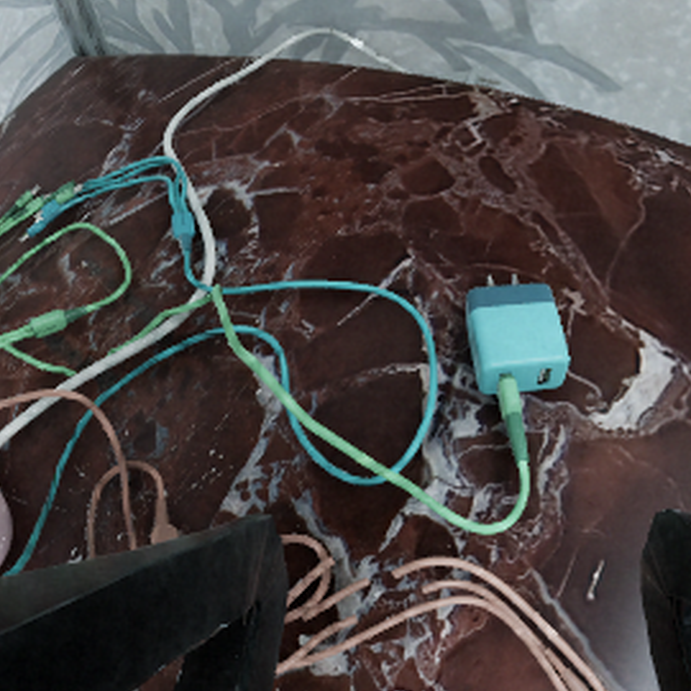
Seen from the camera, the green cable near (31, 328) lies at a depth of 298 mm.
The camera is separated from the teal cable near (185, 223) by 337 mm.
Between the teal cable near (185, 223) and the green cable near (31, 328), the distance is 109 mm.
Out of the spot at (600, 635) and the smaller teal plug near (505, 354), closest to the camera is the spot at (600, 635).
The distance separating the spot at (152, 682) and the smaller teal plug near (505, 354) is roughly 211 mm.
When the spot at (49, 159) and the spot at (152, 682) are compared by camera distance, the farther is the spot at (49, 159).
Measured in 3D, the distance from the spot at (600, 635) to the spot at (11, 236) is 457 mm.
